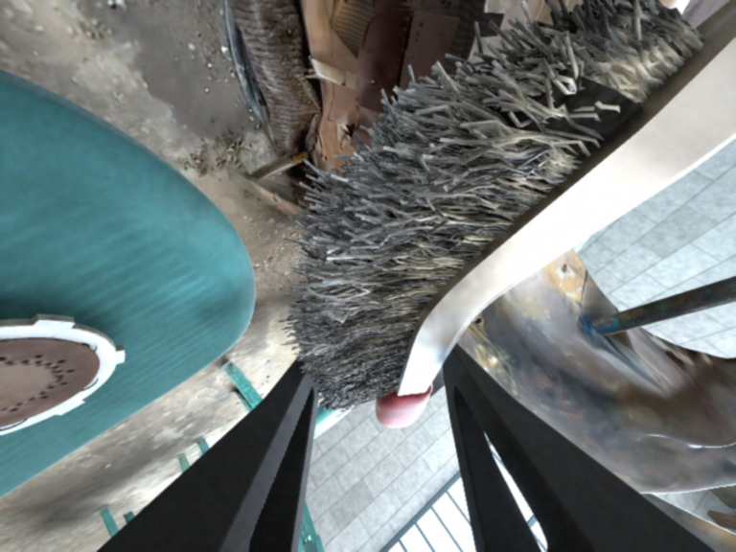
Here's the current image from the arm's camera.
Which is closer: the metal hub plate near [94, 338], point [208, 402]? The metal hub plate near [94, 338].
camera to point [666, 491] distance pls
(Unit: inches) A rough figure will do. 13 in.
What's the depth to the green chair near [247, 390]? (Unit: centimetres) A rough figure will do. 117 cm.
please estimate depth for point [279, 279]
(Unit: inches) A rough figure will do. 39 in.
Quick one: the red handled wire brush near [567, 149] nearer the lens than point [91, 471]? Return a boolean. True
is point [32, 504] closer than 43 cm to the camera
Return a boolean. False
